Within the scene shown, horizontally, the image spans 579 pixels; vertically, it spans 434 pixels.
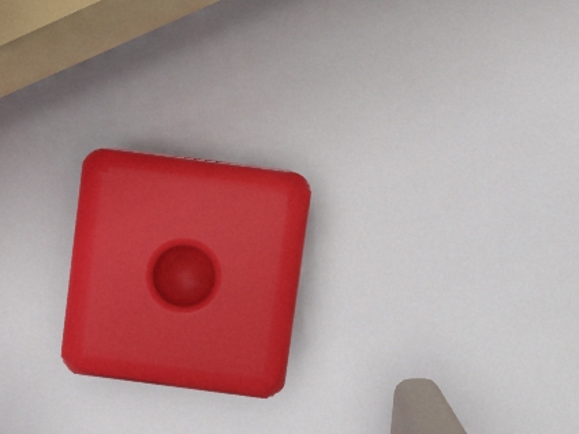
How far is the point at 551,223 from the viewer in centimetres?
21.4

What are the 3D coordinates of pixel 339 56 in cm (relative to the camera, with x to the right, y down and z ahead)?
(0.8, -2.6, 21.0)

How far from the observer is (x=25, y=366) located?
210 millimetres

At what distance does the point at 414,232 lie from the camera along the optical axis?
0.697 ft

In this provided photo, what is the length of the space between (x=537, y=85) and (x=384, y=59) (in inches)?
1.01

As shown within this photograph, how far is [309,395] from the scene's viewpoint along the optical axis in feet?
0.699

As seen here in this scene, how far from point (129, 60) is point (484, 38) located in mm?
59

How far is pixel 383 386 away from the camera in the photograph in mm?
214

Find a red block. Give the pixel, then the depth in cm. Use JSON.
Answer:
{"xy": [206, 284], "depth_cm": 18.1}

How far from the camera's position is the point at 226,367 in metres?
0.178

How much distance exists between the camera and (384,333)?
0.213 m

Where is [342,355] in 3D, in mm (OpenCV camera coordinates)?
(9, 24, 213)

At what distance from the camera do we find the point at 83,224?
176mm
